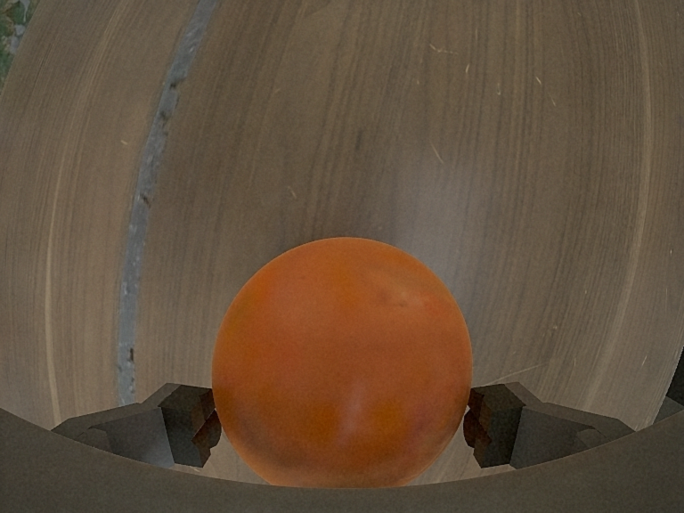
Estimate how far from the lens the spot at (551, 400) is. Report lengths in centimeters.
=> 19.5 cm
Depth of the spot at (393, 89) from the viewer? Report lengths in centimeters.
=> 18.5 cm
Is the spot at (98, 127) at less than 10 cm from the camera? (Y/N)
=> N
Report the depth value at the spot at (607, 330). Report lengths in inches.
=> 7.4 in
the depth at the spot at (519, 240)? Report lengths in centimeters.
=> 18.8 cm
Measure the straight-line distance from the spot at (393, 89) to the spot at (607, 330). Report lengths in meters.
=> 0.227 m
